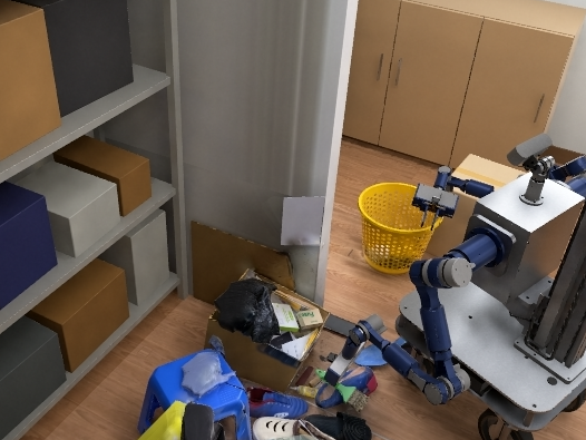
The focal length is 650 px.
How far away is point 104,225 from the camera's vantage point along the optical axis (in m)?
2.024

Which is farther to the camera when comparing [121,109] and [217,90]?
[217,90]

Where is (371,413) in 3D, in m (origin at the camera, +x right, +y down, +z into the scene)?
(0.264, 0.652, 2.214)

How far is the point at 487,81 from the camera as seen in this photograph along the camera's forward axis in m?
3.121

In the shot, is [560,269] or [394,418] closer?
[560,269]

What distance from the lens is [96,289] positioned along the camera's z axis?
6.986ft

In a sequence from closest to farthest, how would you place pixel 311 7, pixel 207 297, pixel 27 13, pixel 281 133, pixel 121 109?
pixel 27 13 → pixel 311 7 → pixel 121 109 → pixel 281 133 → pixel 207 297

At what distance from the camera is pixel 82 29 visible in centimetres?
172.6

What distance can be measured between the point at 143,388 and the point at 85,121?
3.165 feet

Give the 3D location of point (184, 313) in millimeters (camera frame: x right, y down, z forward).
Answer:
(-420, 362, 2531)

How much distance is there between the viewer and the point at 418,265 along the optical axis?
1751 mm

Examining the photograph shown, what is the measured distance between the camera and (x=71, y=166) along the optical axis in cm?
212.1

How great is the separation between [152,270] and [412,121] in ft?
5.533

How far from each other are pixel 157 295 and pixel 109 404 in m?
0.439

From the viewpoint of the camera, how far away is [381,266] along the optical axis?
276.0 cm

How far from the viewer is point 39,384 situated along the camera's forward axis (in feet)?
6.515

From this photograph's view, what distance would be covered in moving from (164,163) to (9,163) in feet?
2.472

